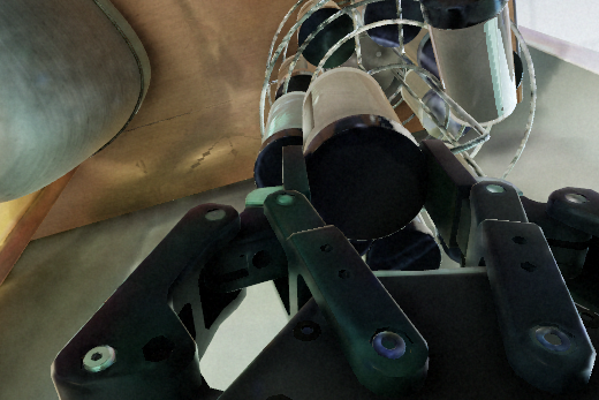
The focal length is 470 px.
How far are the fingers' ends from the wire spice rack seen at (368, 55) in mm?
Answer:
309 millimeters
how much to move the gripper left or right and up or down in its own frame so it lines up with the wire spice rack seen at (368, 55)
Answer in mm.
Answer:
right by 59 millimeters and down by 24 millimeters
